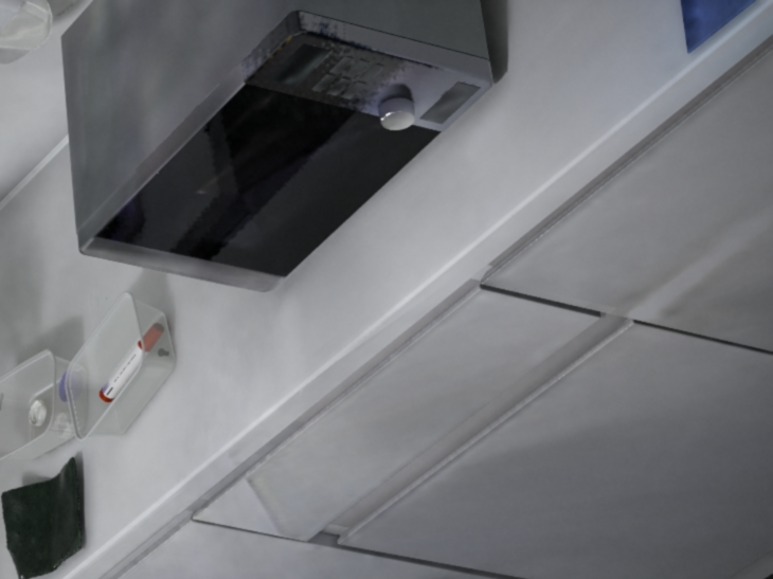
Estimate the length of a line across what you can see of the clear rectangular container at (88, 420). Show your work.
Physical size ≈ 18.1 cm
Edge pixels: (73, 430), (161, 312)
Apparent size = √((161 − 73)² + (430 − 312)²) = 147 px
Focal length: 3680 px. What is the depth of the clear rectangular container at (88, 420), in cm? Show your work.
Distance from the camera = focal length × physical size / apparent size = 3680 × 18.1 / 147 = 453.1 cm
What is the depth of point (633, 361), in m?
4.02
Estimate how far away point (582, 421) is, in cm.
414.1
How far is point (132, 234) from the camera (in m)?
3.94
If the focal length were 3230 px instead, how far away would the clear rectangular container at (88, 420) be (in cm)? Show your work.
Distance from the camera = focal length × physical size / apparent size = 3230 × 18.1 / 147 = 397.7 cm
